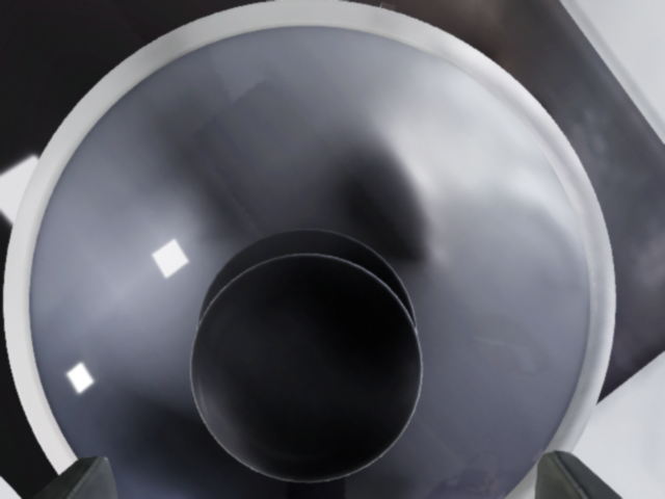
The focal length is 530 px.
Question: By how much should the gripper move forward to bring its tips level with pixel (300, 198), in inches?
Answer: 2.9 inches

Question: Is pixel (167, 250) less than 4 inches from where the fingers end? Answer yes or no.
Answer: yes

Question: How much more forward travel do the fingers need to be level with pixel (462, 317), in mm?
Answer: 62 millimeters

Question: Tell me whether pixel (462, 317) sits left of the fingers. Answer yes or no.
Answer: no

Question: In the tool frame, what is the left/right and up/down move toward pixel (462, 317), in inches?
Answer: right 1.6 inches, down 0.4 inches

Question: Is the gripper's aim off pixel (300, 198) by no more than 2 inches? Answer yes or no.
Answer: yes

